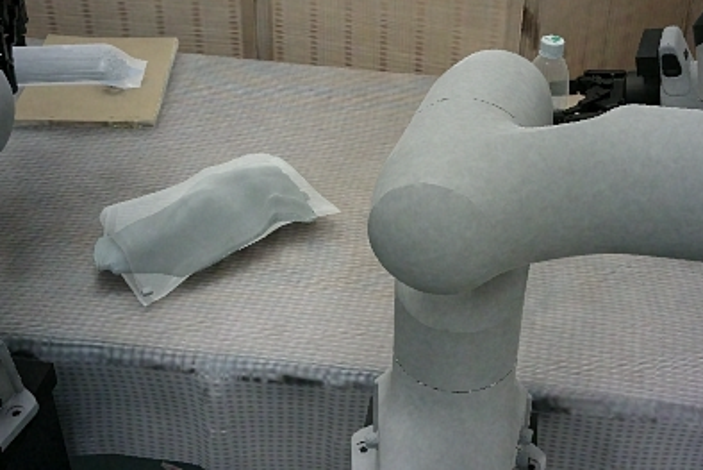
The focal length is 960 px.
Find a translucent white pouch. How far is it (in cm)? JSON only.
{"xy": [157, 231], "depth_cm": 110.9}
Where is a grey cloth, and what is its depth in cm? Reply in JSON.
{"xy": [111, 252], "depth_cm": 111.8}
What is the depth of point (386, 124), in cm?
148.3
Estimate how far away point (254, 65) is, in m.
1.623
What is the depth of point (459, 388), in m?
0.800
